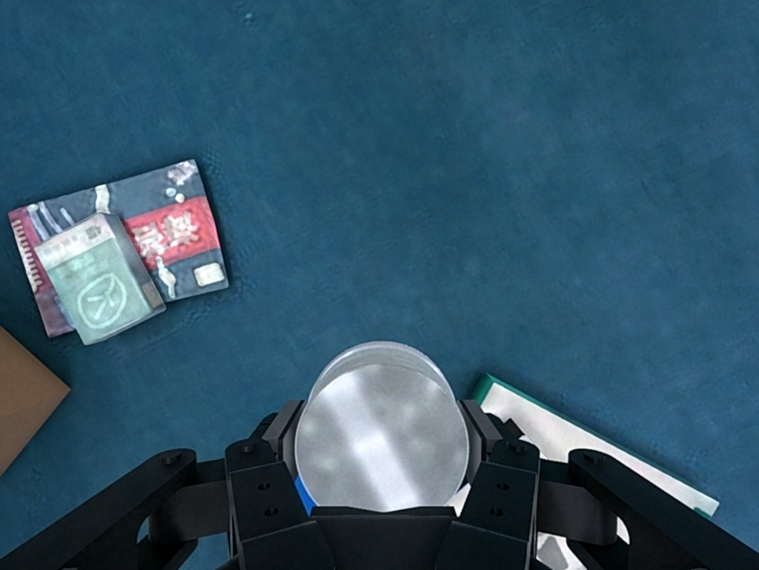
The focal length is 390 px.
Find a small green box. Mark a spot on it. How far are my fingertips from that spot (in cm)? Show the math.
Where the fingertips would meet: pixel (381, 426), depth ≈ 15.0 cm
Small green box: pixel (122, 297), depth ≈ 26.7 cm
Ahead = object depth - fingertip depth = 26.7 - 15.0 = 11.7 cm
Right of the fingertips ≈ -17.8 cm
Down from the fingertips ≈ -4.6 cm
Straight-line distance = √(ahead² + right² + down²) = √(11.7² + (-17.8)² + (-4.6)²) = 21.8 cm
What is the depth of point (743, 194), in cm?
29.5
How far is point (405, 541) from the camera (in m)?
0.072
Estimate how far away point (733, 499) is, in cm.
30.8
